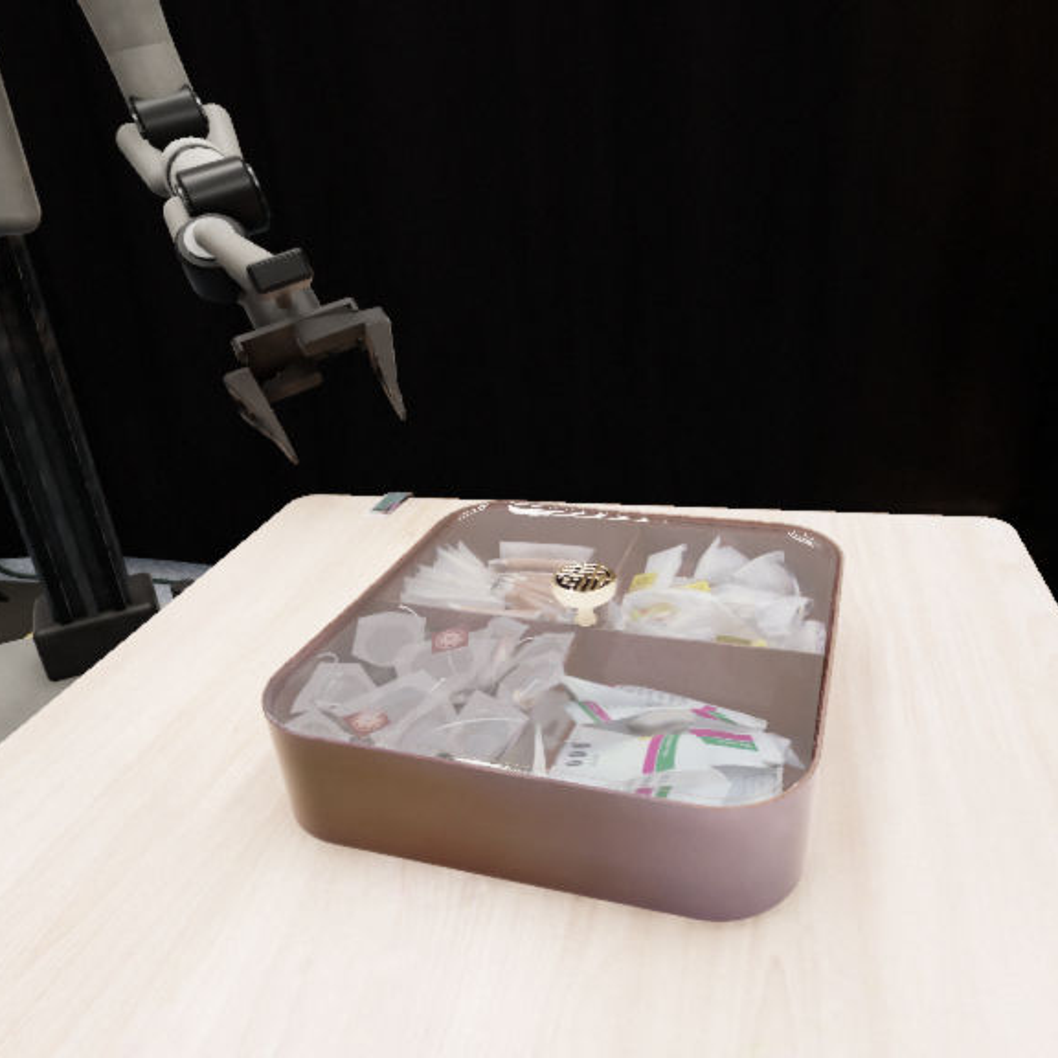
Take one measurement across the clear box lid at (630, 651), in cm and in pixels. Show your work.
Actual span ~ 25.0 cm
Endpoints: (343, 615), (820, 675)
Span in pixels = sqrt((820 - 343)**2 + (675 - 615)**2) = 481 px
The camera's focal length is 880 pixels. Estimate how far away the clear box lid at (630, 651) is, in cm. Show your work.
Distance from the camera = focal length * actual span / span in pixels = 880 * 25.0 / 481 = 45.7 cm
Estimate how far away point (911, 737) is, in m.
0.46
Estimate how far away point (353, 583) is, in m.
0.63
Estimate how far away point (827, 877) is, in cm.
38.1
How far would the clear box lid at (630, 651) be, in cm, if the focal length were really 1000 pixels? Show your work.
Distance from the camera = focal length * actual span / span in pixels = 1000 * 25.0 / 481 = 52.0 cm
